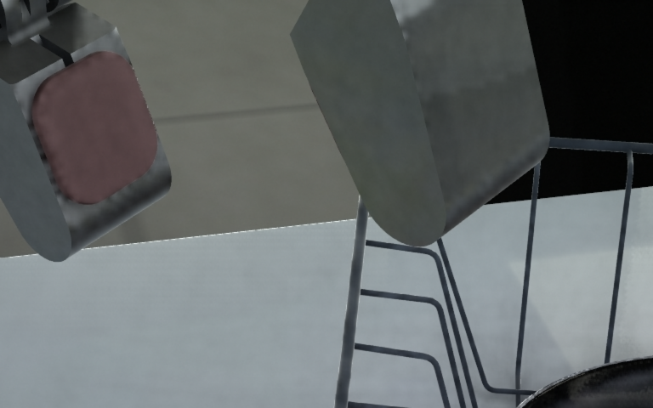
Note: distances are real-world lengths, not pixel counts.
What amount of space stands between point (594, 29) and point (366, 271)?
13.92 inches

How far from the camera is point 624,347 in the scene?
0.66 m

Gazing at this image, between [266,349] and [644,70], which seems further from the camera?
[644,70]

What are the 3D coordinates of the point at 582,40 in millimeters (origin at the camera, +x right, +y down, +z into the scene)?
(141, -90, 1005)

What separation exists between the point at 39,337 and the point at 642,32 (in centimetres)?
47.5

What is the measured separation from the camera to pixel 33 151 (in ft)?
1.35

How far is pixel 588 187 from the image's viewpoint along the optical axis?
106.1 cm

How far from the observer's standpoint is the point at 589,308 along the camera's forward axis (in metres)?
0.68

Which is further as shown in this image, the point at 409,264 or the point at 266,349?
the point at 409,264

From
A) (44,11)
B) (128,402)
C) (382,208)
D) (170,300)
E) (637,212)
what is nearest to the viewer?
(382,208)

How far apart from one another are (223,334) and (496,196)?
0.41 metres

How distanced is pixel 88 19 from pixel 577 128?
642 mm

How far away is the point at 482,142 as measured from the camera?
0.33m

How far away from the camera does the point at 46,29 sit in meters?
0.42

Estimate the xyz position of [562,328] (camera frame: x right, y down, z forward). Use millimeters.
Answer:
(87, 46, 673)

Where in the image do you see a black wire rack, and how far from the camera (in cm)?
(354, 290), 54.5 cm

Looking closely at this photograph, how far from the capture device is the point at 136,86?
1.394 ft

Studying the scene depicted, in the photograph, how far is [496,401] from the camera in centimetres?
63.4
